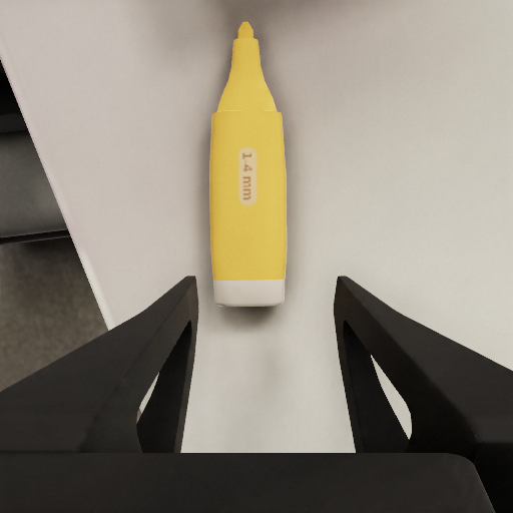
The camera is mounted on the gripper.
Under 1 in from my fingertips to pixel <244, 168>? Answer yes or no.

no

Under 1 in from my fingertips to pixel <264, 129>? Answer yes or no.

no

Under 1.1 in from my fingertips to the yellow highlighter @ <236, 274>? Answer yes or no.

yes

